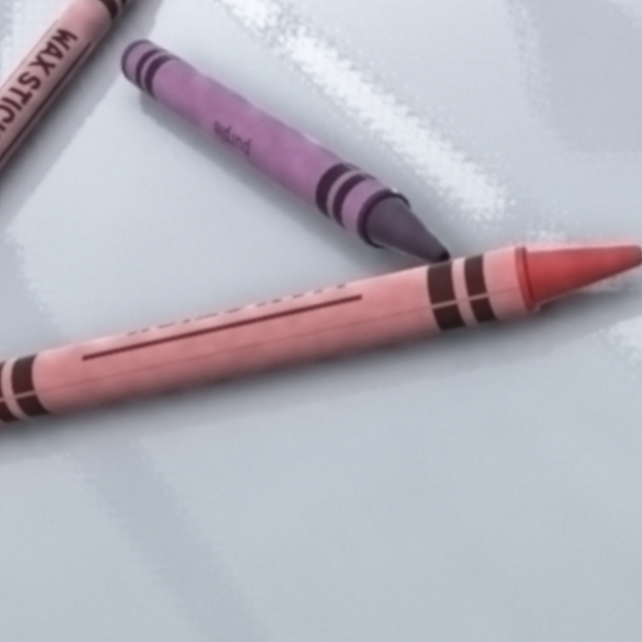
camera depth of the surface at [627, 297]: 0.159m
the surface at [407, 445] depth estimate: 0.154m
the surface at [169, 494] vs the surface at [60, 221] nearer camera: The surface at [169, 494]
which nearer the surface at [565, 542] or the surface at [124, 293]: The surface at [565, 542]
